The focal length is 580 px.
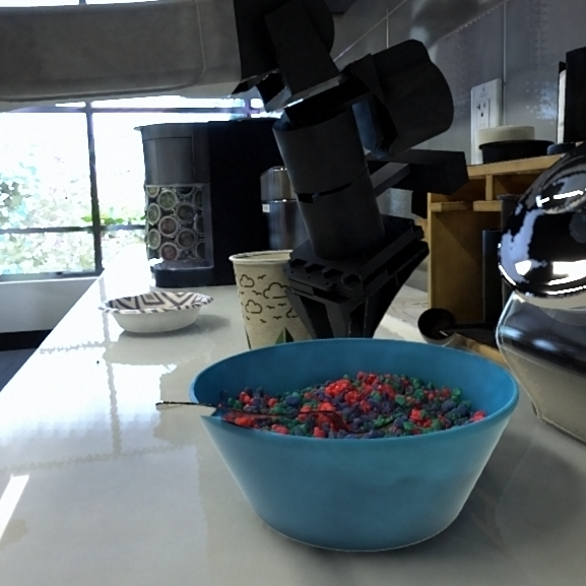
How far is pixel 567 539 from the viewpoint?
0.279 m

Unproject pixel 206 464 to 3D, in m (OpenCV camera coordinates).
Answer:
(-0.055, 0.108, 0.370)

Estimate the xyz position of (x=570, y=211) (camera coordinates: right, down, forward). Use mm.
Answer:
(163, -48, 341)

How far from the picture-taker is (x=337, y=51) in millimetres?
1406

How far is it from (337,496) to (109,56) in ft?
0.922

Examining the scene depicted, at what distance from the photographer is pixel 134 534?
0.968ft

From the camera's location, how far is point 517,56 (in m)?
0.720

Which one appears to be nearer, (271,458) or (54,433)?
(271,458)

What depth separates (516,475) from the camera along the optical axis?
0.342m

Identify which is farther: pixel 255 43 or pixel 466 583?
pixel 255 43

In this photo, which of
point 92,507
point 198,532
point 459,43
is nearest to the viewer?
point 198,532

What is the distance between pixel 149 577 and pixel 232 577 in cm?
3.7

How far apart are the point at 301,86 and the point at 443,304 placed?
407 millimetres

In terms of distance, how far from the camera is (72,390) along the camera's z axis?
528 millimetres

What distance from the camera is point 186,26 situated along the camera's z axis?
1.143 feet

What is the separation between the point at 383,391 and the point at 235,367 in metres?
0.095

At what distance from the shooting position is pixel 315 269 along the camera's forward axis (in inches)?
17.25
